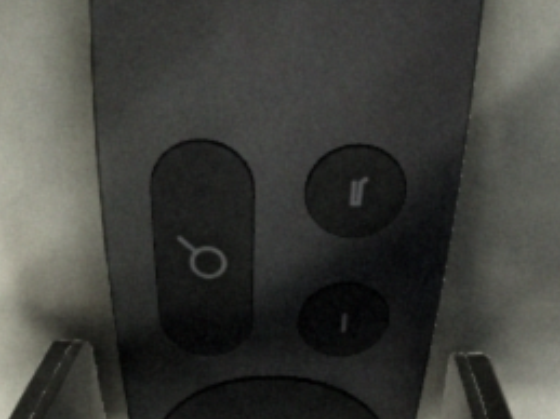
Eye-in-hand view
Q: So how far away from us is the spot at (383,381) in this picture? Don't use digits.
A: ninety millimetres
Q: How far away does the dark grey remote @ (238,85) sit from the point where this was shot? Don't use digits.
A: seventy millimetres
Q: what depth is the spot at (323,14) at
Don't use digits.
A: sixty-six millimetres
